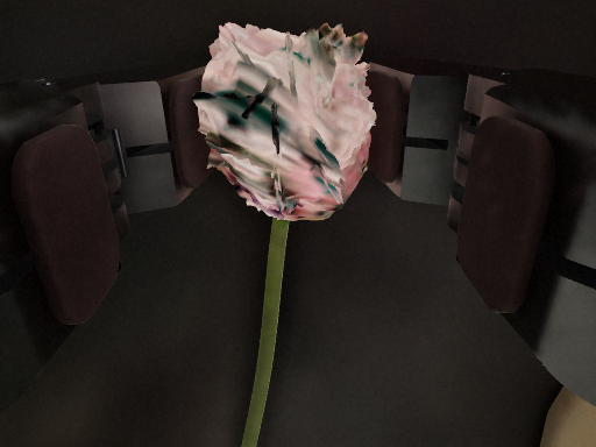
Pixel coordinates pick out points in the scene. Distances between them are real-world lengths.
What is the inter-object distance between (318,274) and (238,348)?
0.047m

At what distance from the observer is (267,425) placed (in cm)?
18.3

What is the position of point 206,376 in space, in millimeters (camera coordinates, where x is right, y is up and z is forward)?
(-39, -66, 180)

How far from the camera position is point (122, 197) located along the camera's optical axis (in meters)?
0.109

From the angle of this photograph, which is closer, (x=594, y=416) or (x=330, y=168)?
(x=330, y=168)

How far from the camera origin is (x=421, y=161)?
0.360ft

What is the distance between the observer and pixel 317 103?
0.383 feet

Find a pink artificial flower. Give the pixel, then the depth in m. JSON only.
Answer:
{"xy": [310, 120], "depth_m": 0.116}

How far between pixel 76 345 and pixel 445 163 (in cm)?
16.3

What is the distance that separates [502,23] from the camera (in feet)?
0.533

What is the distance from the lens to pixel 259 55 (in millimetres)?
119

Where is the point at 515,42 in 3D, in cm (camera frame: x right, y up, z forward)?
(8.5, 7.1, 16.4)

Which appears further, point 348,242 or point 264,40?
point 348,242

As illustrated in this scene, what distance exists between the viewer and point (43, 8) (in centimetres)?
15.9

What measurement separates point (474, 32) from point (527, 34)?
0.83 inches

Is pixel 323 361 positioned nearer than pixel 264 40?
No

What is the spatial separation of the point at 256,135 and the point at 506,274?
0.241 ft

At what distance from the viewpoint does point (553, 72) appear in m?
0.090
